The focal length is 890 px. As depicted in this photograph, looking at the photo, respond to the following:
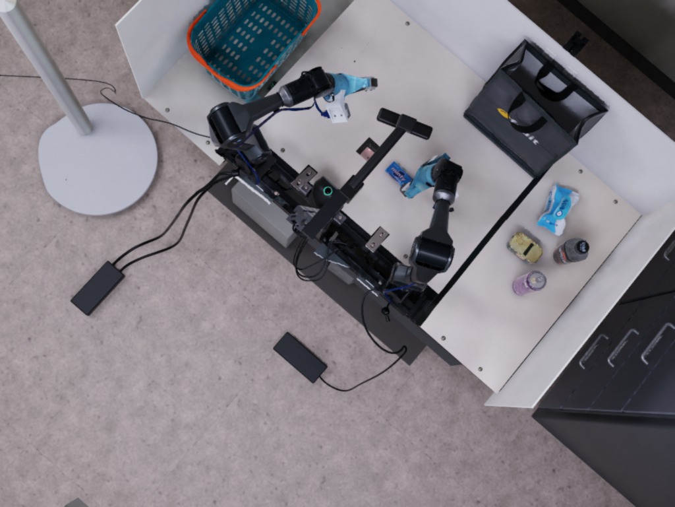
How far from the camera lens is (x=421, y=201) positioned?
103.88 inches

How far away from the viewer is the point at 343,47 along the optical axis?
2.69 m

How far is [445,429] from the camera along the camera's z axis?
333.9 centimetres

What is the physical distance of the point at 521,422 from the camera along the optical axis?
337.0 cm

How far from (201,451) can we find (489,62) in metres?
1.72

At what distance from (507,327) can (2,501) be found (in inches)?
74.56

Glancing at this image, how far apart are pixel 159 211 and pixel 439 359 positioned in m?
1.20

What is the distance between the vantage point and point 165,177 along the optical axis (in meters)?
3.39

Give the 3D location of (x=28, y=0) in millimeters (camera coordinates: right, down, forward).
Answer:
(-1200, -978, 3442)

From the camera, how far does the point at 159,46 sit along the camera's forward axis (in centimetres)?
256.7

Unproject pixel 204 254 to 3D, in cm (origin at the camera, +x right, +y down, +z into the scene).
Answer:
(-50.2, 0.4, 335.5)

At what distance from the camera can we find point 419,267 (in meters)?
2.19

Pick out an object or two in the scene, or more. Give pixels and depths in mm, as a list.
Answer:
- white floor stand (86,179): 3308 mm
- purple can (521,283): 2526 mm
- dark grey bag (520,90): 2305 mm
- tin can (521,241): 2598 mm
- dark bottle (568,255): 2528 mm
- teal basket (260,43): 2817 mm

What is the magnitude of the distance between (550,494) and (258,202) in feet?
5.21

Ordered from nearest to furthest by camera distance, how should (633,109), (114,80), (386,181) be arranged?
1. (633,109)
2. (386,181)
3. (114,80)

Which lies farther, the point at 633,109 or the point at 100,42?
the point at 100,42

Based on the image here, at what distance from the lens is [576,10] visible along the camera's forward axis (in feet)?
11.86

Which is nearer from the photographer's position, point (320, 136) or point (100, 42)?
point (320, 136)
